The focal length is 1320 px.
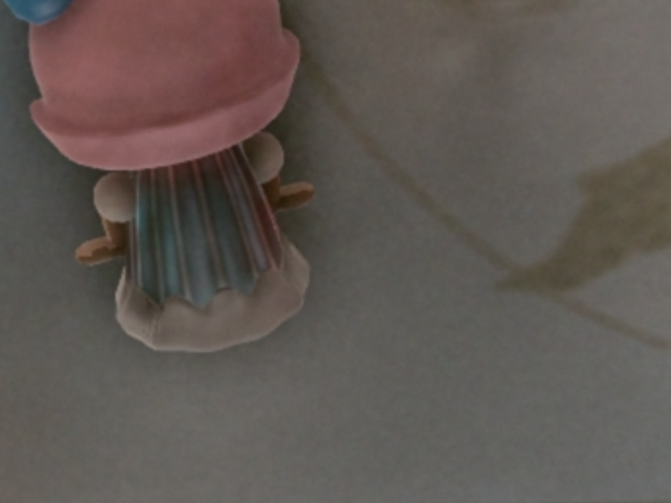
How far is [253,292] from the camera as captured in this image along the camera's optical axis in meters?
0.183

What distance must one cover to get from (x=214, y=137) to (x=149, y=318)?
0.096ft

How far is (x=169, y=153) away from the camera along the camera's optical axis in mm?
169

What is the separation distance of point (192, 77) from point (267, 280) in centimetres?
3.4

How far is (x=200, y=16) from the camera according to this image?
160mm

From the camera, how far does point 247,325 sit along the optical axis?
7.17 inches

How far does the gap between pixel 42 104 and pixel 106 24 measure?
0.022 m

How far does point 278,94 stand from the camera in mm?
173

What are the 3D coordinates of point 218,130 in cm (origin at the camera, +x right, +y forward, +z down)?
(-1.5, 16.8, -1.6)

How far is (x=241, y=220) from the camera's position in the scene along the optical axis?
7.11 inches

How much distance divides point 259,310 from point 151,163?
0.087 feet

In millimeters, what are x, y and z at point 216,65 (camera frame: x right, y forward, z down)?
(-15, 163, -23)

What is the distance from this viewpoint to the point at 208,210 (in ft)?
0.584

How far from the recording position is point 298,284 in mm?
188

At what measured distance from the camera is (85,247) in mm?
185

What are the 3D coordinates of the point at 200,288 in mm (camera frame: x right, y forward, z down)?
(-19, 181, 5)
